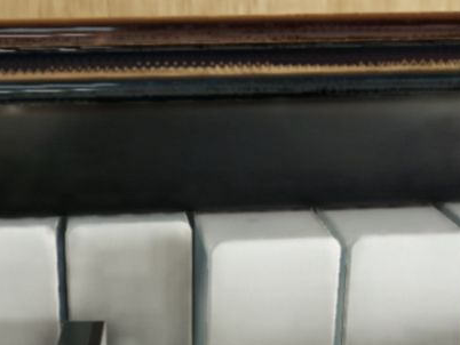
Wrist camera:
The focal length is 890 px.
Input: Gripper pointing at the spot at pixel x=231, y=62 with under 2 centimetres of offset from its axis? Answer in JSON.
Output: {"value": false}
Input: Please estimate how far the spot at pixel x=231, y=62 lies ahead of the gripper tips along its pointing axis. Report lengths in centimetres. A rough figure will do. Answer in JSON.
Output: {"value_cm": 2}
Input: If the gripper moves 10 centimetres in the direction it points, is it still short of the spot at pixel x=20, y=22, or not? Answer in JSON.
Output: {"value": false}
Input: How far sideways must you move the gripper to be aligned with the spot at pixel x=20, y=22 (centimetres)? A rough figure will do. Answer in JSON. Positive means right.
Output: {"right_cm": -6}
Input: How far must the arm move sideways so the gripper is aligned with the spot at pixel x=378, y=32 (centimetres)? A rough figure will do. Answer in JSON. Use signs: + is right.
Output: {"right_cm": 2}
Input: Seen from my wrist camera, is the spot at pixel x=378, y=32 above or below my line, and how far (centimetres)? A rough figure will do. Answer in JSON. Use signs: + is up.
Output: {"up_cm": 5}
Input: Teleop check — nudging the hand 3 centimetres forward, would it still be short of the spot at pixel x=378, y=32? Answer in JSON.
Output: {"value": true}
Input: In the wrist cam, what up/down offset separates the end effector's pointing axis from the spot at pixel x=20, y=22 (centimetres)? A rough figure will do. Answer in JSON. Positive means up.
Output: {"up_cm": 6}
